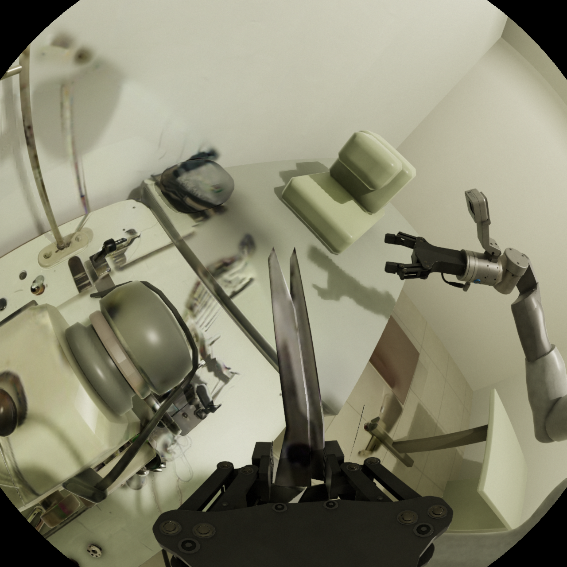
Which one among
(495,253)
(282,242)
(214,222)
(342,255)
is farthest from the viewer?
(342,255)

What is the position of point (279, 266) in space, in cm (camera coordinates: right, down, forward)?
(-0.2, -1.1, 14.7)

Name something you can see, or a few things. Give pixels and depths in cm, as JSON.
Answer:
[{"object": "scissors", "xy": [285, 305], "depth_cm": 13.4}]

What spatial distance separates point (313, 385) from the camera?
113 mm

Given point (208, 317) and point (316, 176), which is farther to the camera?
point (316, 176)

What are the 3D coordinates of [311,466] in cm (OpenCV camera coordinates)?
(1.4, 9.0, 9.4)

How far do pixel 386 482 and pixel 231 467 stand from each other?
0.209 feet

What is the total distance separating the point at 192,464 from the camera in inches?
9.47

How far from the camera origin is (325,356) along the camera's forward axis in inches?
16.17

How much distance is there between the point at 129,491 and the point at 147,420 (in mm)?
109

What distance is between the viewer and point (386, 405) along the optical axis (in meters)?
1.45

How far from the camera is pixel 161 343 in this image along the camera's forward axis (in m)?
0.13

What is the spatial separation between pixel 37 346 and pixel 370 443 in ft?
5.45

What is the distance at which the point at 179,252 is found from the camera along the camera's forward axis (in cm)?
40.2

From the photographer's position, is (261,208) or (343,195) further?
(343,195)

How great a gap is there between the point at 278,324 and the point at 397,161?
1.749 feet

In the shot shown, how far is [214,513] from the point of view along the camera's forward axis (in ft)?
0.16

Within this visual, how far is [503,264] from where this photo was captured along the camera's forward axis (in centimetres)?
29.9
